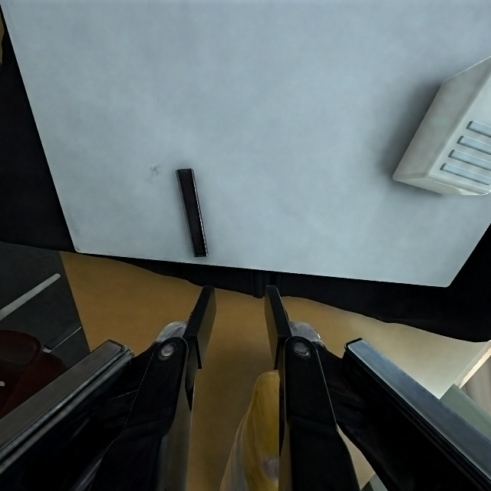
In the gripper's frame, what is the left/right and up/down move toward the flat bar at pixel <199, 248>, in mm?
To line the gripper up with the flat bar at pixel <199, 248> in its own frame, it should move 30 millimetres left and 28 millimetres up.
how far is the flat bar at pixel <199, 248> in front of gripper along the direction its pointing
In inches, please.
The flat bar at pixel <199, 248>: 0.7 inches.
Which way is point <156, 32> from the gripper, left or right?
Left, as far as I can tell.
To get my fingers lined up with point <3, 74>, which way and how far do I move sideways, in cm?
Roughly 14.3 centimetres left.
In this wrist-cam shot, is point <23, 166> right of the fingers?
No.
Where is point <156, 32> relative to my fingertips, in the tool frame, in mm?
The hand-frame displacement from the fingertips to point <156, 32> is 40 millimetres left, 140 millimetres up and 22 millimetres forward.
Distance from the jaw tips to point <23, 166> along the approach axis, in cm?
Around 2.5 centimetres forward.
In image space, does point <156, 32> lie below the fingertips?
No.
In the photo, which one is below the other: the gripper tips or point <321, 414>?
In the photo, point <321, 414> is below the gripper tips.
